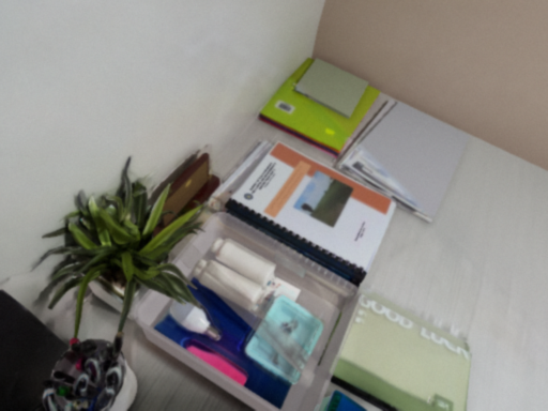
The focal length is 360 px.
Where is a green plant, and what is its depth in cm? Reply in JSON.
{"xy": [102, 267], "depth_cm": 49.6}
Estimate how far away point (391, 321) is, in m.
0.630
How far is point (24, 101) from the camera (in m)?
0.334
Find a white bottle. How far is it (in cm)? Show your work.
Location: (226, 247)
Edges: (212, 243), (275, 279)
Apparent size = √((275 − 212)² + (279 − 243)²) = 73 px
Real size ≈ 13.3 cm
Distance from the camera = focal length × real size / apparent size = 360 × 13.3 / 73 = 65.6 cm
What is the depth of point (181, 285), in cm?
50.7
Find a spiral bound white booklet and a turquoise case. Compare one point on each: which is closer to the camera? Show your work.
Spiral bound white booklet: pixel (360, 217), depth ≈ 75.8 cm
Turquoise case: pixel (306, 334), depth ≈ 60.3 cm
Depths: 60.3 < 75.8
Answer: turquoise case
